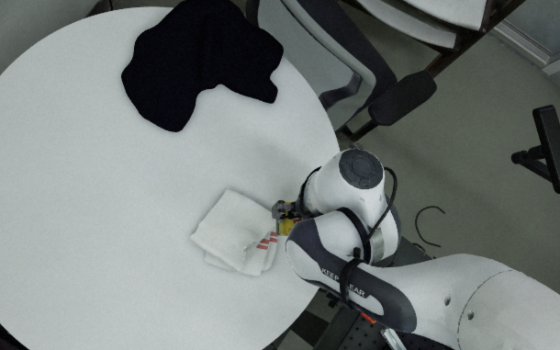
Operator: 200 cm — is the white towel @ (242, 248) closer than that to the camera?
Robot: Yes.
Operator: If I'm looking through this camera, how far away is the black cloth garment @ (237, 52)?
Robot: 113.1 cm.
Operator: Please tell me the depth of the point at (17, 89) as seen from the camera.
Robot: 105.6 cm.
